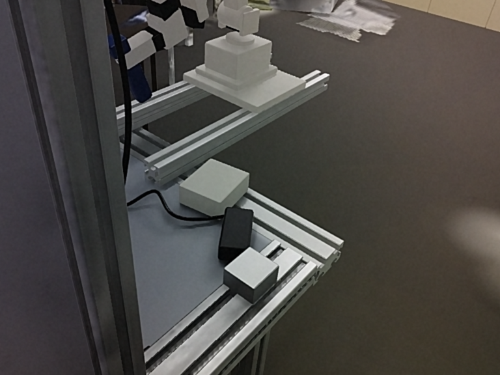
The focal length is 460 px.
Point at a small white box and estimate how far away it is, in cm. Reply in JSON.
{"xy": [208, 196], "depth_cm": 54.0}
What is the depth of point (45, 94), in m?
0.184
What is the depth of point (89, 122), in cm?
21.2
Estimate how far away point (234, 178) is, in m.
0.572
